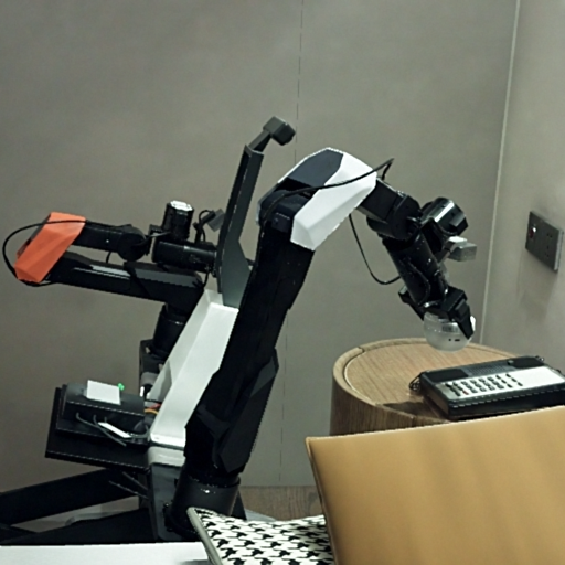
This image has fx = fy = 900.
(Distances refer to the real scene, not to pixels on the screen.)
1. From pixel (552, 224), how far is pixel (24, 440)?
1.38 m
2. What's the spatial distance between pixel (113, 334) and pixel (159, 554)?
1.20 m
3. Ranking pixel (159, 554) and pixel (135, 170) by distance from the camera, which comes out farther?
pixel (135, 170)
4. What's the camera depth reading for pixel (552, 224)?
1.88 m
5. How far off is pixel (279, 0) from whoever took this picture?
2.04 m
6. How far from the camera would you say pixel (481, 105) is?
2.16 m
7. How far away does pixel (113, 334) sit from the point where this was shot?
2.23 m
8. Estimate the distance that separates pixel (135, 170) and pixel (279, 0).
0.51 m
